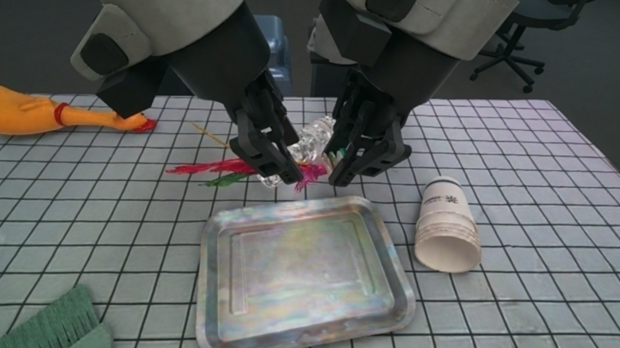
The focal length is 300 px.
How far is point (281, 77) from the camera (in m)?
0.809
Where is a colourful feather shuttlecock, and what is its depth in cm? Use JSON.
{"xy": [239, 165], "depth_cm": 31.9}
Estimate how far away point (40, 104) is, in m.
0.501
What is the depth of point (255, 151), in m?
0.234
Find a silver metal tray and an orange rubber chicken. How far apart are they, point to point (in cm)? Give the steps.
Silver metal tray: at (312, 256), depth ≈ 40.1 cm
Orange rubber chicken: at (8, 111), depth ≈ 48.7 cm
Difference across the image ≈ 53.6 cm
Depth difference = 48.7 - 40.1 = 8.6 cm
Straight-line distance = sqrt(difference across the image^2 + depth difference^2) = sqrt(53.6^2 + 8.6^2) = 54.3 cm
